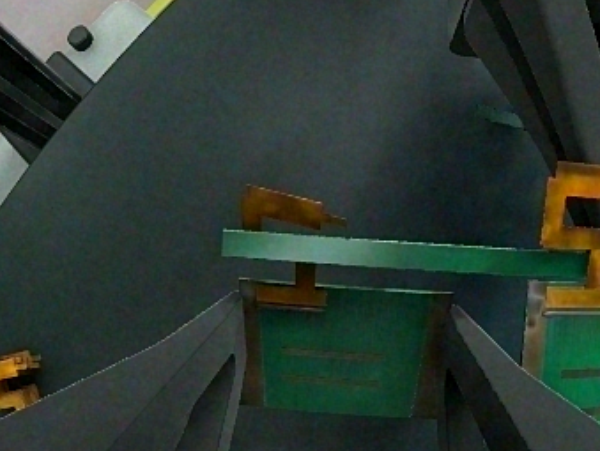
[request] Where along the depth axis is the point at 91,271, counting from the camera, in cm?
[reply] about 17.8 cm
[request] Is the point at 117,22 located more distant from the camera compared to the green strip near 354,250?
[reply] yes
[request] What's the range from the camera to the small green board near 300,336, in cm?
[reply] about 11.3 cm
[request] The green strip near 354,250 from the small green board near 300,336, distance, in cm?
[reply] about 3.0 cm
